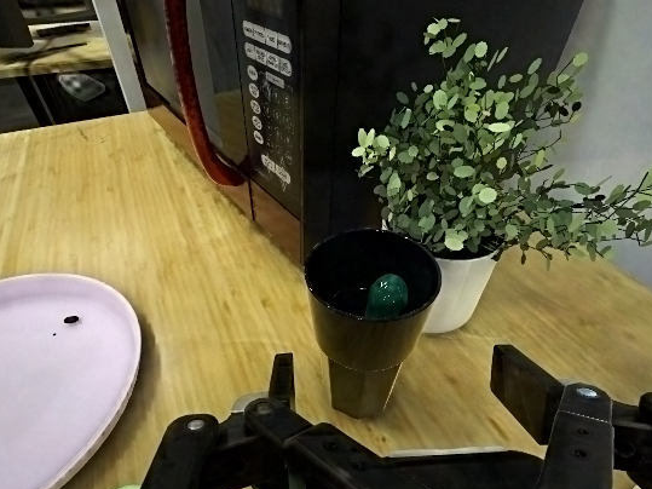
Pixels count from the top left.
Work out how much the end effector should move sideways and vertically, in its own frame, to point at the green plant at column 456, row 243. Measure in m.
0.053m right / 0.041m up.
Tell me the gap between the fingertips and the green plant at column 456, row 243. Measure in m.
Roughly 0.093m.
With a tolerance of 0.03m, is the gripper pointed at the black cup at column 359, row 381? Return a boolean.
False
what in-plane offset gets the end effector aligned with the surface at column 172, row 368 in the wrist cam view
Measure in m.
0.152m left / 0.077m down.
